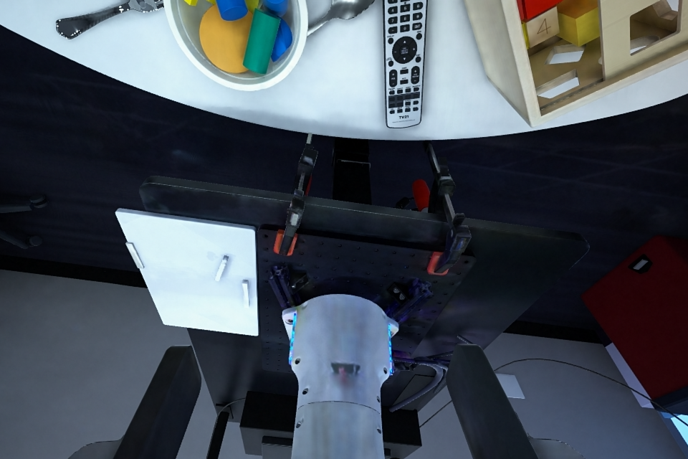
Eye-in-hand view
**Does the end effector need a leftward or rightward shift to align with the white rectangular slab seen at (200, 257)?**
left

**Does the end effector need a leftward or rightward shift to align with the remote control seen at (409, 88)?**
right

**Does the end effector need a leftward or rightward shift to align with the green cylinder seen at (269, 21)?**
left

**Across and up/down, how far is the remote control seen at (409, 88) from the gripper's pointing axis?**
113 mm right / 41 mm up

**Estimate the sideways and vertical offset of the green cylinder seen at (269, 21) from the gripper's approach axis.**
58 mm left / 112 mm up

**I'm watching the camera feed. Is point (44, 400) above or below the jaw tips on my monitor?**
below

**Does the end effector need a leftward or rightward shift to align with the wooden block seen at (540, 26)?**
right

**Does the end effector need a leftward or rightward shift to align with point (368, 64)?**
right

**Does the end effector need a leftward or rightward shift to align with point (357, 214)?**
right

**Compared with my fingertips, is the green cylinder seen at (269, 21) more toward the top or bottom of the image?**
top

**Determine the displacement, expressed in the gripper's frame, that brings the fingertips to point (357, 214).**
45 mm right / 97 mm down / 280 mm forward

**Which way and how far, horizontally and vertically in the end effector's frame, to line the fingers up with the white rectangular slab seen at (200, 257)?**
184 mm left / 183 mm down

